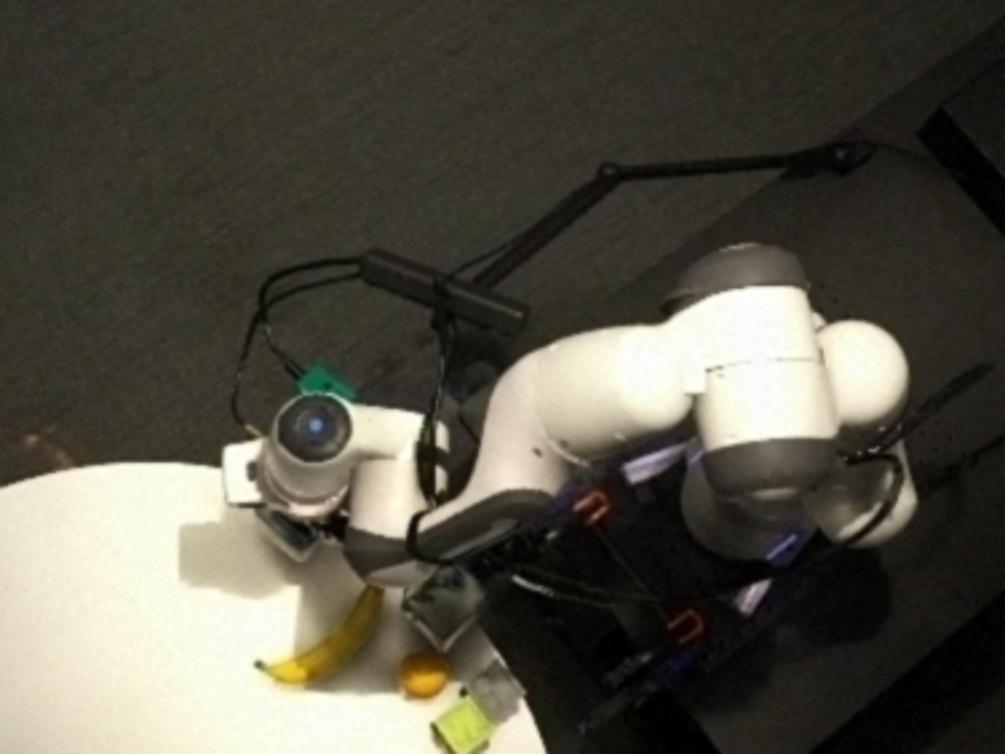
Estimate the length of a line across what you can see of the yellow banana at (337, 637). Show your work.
Actual size: about 15.1 cm
Edges: (276, 679), (381, 607)
Size in pixels = sqrt((381 - 276)^2 + (679 - 607)^2) = 127 px
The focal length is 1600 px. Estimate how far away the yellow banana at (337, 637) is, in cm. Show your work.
Depth = focal length * actual size / size in pixels = 1600 * 15.1 / 127 = 190.2 cm
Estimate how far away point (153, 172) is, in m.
2.893
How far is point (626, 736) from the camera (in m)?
2.673
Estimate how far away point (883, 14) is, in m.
3.111
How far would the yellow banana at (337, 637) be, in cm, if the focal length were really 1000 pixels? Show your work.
Depth = focal length * actual size / size in pixels = 1000 * 15.1 / 127 = 118.9 cm
